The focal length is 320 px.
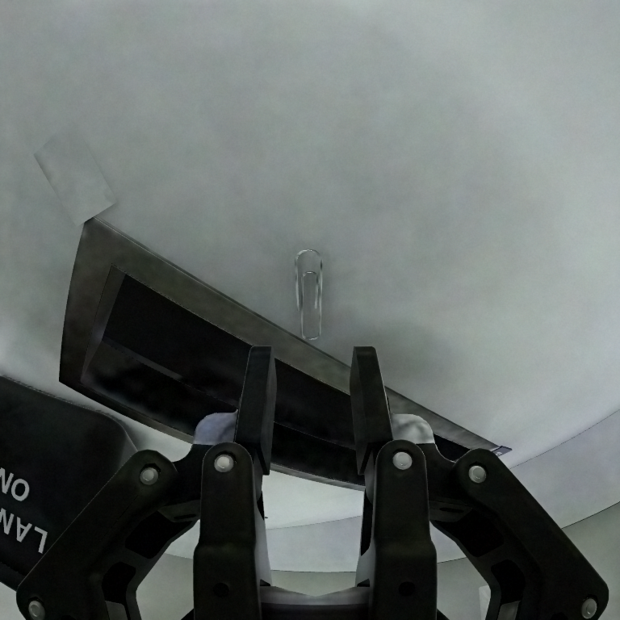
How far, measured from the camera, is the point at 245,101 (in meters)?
0.076

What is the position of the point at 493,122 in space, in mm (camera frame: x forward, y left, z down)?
(75, -56, -58)

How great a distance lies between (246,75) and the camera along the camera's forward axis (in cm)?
7.0

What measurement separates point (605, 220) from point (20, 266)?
27.6cm

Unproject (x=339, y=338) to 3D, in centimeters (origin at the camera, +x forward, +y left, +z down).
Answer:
(14.2, -1.3, 1.3)

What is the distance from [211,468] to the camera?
64 mm

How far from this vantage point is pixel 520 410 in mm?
199

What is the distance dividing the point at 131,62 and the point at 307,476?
1.063 ft

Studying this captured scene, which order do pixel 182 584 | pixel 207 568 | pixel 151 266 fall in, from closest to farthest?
1. pixel 207 568
2. pixel 151 266
3. pixel 182 584

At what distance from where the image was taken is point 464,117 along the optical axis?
7.5 cm

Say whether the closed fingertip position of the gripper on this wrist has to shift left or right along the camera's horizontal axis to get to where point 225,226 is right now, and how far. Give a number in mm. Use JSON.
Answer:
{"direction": "left", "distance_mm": 30}

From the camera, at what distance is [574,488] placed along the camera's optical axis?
229 mm

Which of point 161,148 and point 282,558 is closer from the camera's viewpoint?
point 161,148

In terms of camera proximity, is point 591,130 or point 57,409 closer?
point 591,130

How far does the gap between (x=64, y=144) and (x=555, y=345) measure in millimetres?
252

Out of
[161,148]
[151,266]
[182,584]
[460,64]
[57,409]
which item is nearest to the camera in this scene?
[460,64]

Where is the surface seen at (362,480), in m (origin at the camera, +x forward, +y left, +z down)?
(0.310, -0.058, 0.186)

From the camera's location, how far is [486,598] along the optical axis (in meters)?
0.239

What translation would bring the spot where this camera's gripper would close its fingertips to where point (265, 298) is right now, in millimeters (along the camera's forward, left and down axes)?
(17, 19, -23)

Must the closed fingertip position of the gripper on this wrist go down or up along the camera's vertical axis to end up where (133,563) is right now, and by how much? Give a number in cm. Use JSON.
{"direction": "down", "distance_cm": 4.4}

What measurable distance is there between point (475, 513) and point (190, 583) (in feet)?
2.682

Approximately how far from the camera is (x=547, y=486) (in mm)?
258

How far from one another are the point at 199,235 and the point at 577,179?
0.469ft

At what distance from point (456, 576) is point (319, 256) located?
46.4 cm

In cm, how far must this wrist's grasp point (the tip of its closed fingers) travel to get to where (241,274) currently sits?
4.3

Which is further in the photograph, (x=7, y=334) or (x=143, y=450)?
(x=7, y=334)

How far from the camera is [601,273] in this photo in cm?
11.0
